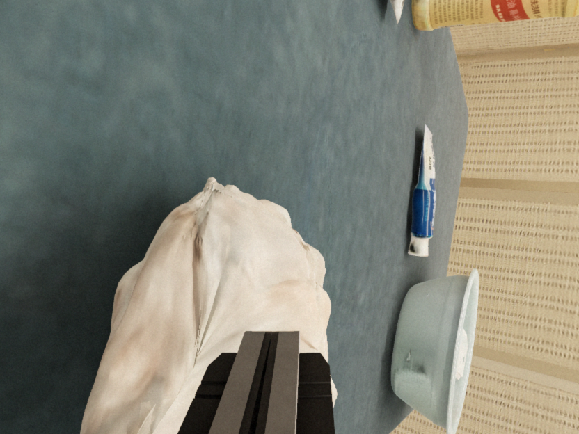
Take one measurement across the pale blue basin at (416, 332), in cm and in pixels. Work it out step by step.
True size ≈ 20.4 cm
Opposite edges: (423, 415), (443, 276)
Size in pixels = √((443 − 423)² + (415 − 276)²) = 140 px
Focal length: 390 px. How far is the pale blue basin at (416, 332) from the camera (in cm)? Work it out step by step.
Distance = focal length × true size / size in pixels = 390 × 20.4 / 140 = 56.8 cm
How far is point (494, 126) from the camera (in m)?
1.368
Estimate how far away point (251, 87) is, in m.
0.237
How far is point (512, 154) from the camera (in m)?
1.307
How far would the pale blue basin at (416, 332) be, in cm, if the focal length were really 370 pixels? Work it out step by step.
Distance = focal length × true size / size in pixels = 370 × 20.4 / 140 = 53.9 cm
